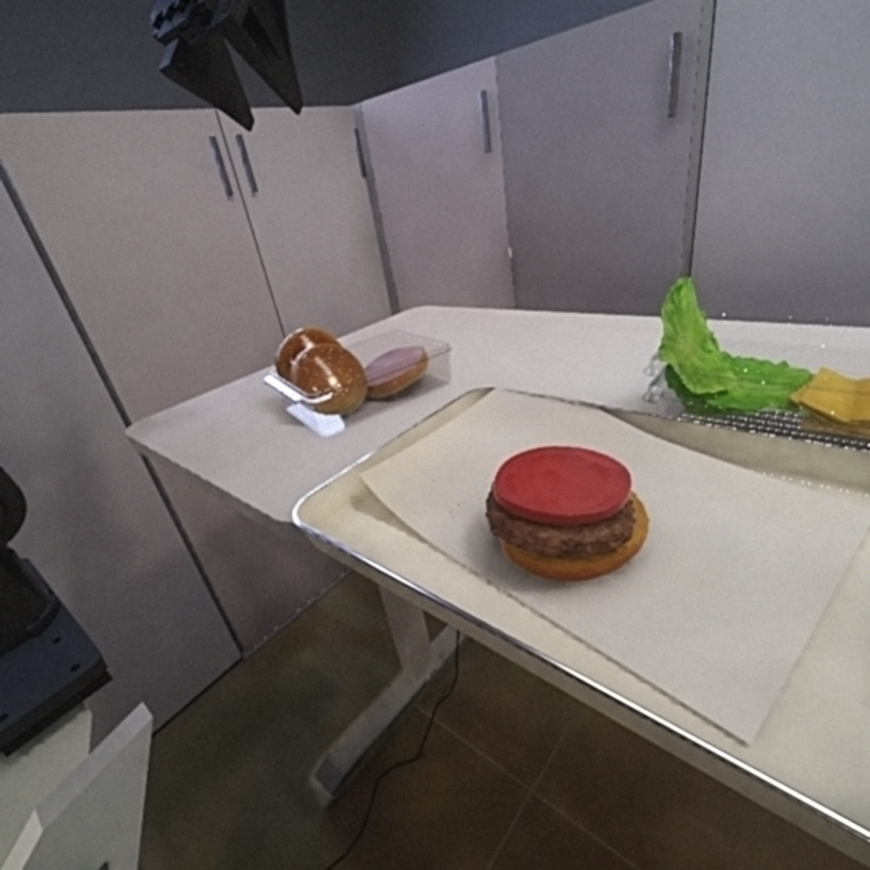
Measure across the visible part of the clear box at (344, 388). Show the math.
True size ≈ 20.9 cm
Opposite edges: (285, 408), (449, 353)
Apparent size = √((449 - 285)² + (408 - 353)²) = 173 px
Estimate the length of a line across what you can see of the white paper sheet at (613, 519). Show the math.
True size ≈ 29.1 cm
Opposite edges: (443, 426), (814, 629)
Apparent size = √((814 - 443)² + (629 - 426)²) = 423 px
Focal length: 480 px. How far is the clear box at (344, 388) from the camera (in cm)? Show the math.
Depth = focal length × true size / apparent size = 480 × 20.9 / 173 = 58.0 cm
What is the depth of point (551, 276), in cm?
106.7
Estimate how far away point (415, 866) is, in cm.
85.5
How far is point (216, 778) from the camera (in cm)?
104.0
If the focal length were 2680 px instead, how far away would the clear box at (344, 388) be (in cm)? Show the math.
Depth = focal length × true size / apparent size = 2680 × 20.9 / 173 = 323.8 cm
